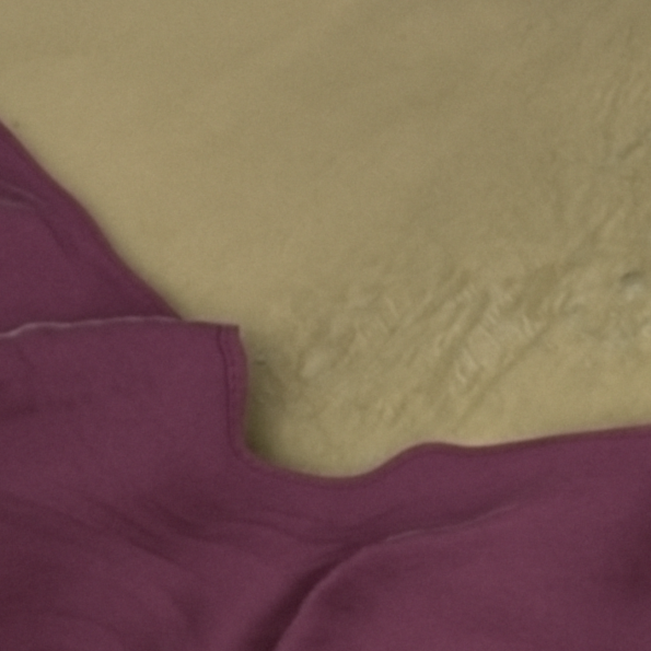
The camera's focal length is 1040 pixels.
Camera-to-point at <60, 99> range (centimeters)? I'd say 38.9 centimeters.
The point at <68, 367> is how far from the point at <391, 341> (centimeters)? Somewhere around 9.4 centimeters.
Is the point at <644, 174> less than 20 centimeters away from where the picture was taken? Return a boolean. false
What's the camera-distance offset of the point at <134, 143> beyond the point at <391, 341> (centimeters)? About 6.0 centimeters further away.
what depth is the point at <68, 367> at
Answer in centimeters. It's about 28.2 centimeters away.
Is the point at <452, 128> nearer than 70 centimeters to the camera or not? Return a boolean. true
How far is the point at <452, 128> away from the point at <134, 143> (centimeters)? About 11.0 centimeters apart.
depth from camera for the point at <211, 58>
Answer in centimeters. Roughly 38.8 centimeters from the viewpoint.
